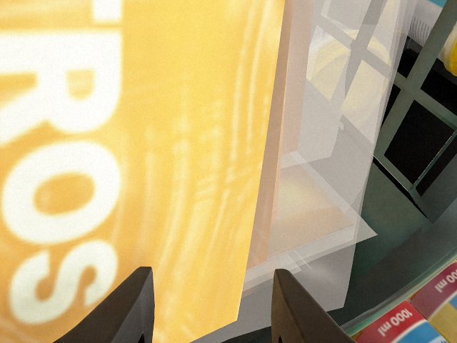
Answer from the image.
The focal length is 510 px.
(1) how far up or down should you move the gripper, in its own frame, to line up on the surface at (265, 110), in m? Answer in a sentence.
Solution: The gripper's vertical error to the surface at (265, 110), expressed in its own frame, is 0.024 m up.
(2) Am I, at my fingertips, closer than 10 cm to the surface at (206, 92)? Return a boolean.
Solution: True
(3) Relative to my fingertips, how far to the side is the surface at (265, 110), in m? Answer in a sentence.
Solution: For the fingers to line up with the surface at (265, 110), the hand should shift 0.015 m to the right.
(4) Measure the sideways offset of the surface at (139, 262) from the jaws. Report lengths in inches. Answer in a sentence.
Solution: Seen from the wrist camera, the surface at (139, 262) is offset from the fingertips by 0.8 in to the left.
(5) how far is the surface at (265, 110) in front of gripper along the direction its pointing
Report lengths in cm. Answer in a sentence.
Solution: The forward distance from the fingertips along the gripper's axis to the surface at (265, 110) is 4.9 cm.
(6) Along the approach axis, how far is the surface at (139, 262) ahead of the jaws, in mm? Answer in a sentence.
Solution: Depth-wise, along the approach, the surface at (139, 262) lies in front of the fingers by 17 mm.
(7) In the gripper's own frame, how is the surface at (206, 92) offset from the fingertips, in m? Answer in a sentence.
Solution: Using the gripper's own axes, the move from the fingertips to the surface at (206, 92) is 0.002 m to the left, 0.037 m up and 0.030 m forward.
